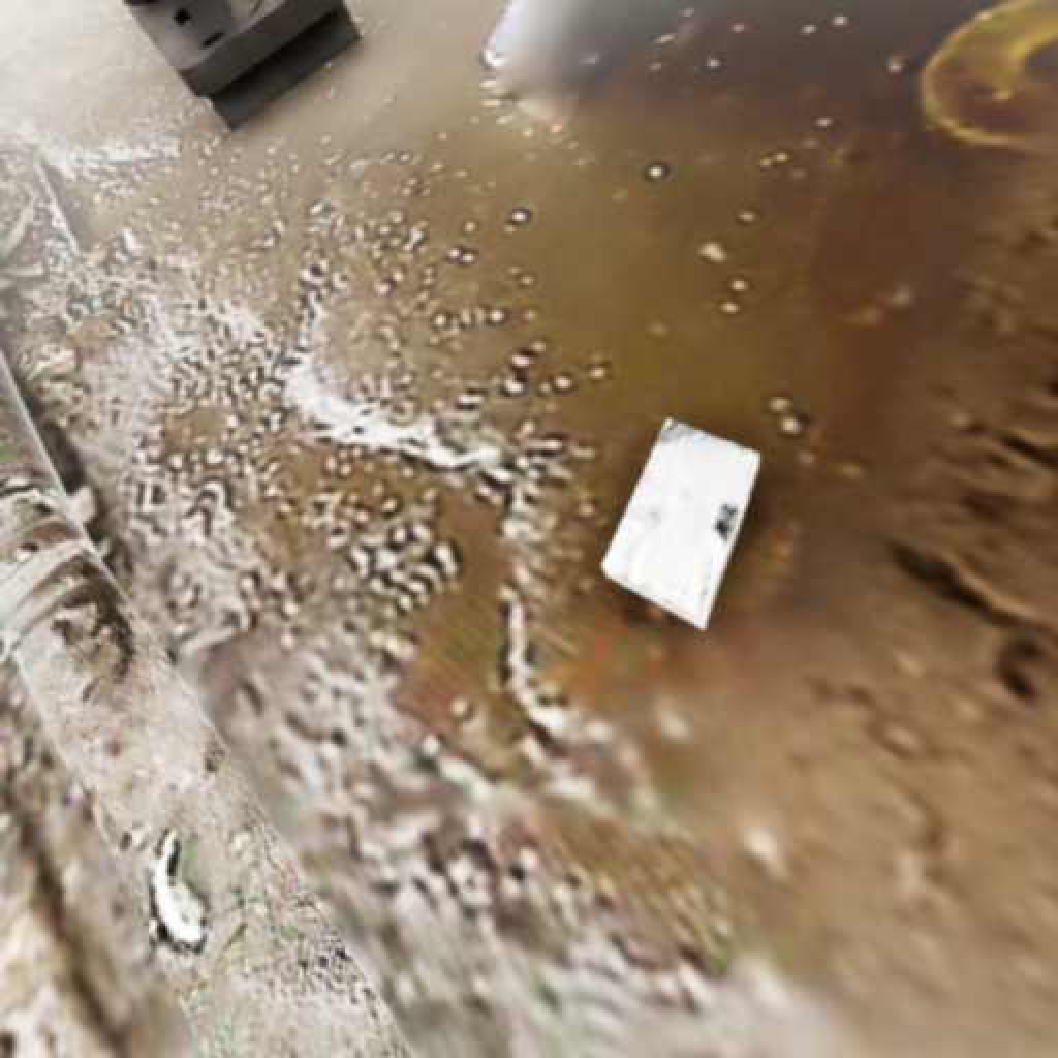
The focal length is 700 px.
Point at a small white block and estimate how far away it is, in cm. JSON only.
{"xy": [678, 486], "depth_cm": 13.3}
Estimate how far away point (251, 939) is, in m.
0.13
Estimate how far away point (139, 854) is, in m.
0.14
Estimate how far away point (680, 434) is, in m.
0.14
